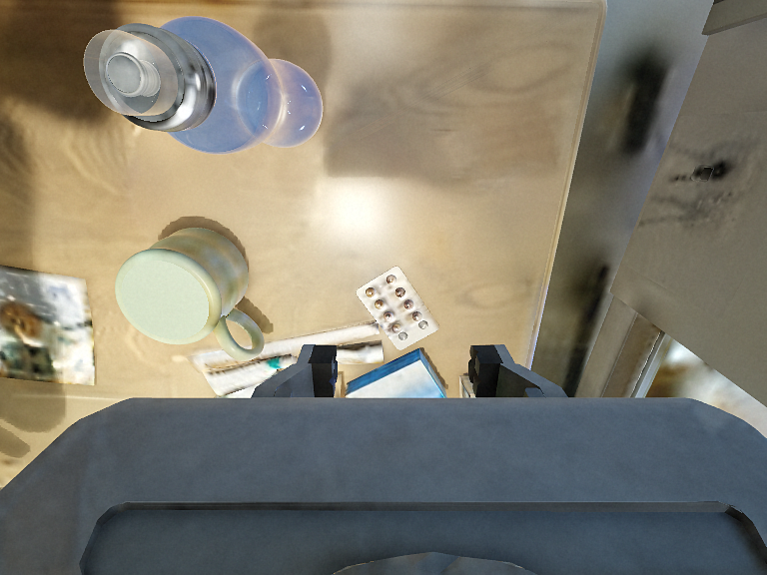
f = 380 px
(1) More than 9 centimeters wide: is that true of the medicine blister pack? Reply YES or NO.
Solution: NO.
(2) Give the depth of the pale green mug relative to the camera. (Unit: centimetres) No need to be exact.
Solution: ~35 centimeters.
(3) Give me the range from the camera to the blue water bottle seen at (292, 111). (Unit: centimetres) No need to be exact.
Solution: ~28 centimeters.
